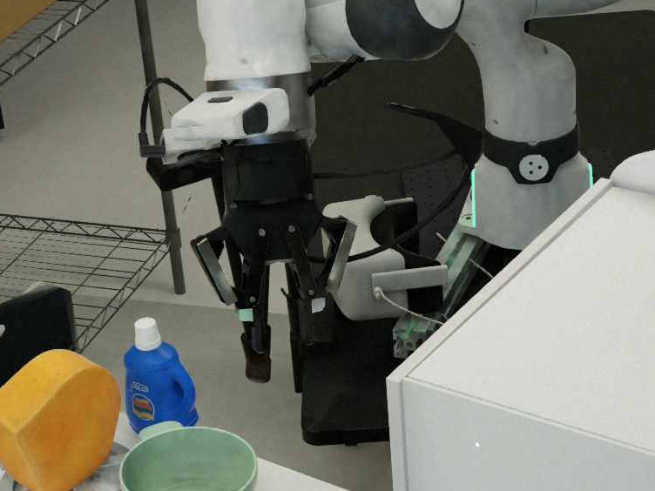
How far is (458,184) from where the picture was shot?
4.528 ft

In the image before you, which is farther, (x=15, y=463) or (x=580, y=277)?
(x=15, y=463)

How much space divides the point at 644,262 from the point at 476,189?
97.5cm

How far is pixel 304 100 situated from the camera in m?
1.322

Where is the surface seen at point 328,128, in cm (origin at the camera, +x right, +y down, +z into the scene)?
(0.2, -18.1, 253.2)

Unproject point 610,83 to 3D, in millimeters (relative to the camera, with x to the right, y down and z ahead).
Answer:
(447, -257, 2598)

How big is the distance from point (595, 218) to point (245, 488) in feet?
1.379

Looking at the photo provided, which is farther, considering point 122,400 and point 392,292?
point 122,400

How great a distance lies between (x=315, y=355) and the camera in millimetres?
1951

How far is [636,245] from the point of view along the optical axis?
3.552ft

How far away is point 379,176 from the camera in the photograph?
2.369 m

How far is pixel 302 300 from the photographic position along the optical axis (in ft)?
4.487

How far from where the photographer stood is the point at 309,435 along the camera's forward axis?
1.820 m

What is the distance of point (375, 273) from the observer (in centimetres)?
187.4

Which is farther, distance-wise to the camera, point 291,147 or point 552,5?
point 552,5

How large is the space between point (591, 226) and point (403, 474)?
0.233m

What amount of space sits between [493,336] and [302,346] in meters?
0.960
